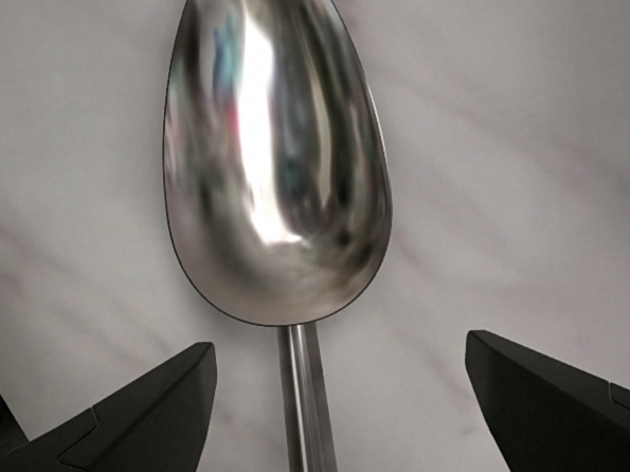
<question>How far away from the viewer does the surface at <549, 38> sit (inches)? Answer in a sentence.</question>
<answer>The distance from the camera to the surface at <549, 38> is 10.3 inches.</answer>
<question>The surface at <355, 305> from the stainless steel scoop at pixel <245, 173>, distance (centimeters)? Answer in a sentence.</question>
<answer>The real-world distance between the surface at <355, 305> and the stainless steel scoop at pixel <245, 173> is approximately 9.4 centimeters.</answer>
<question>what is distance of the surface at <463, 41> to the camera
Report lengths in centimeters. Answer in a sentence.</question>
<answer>The camera sees the surface at <463, 41> at a depth of 25.4 centimeters.</answer>
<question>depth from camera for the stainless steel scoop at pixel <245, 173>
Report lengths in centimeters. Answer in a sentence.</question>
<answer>The estimated depth of the stainless steel scoop at pixel <245, 173> from the camera is 23.6 centimeters.</answer>
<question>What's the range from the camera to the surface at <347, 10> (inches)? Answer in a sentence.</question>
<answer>The estimated depth of the surface at <347, 10> from the camera is 9.6 inches.</answer>
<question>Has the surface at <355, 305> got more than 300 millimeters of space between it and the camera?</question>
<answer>no</answer>
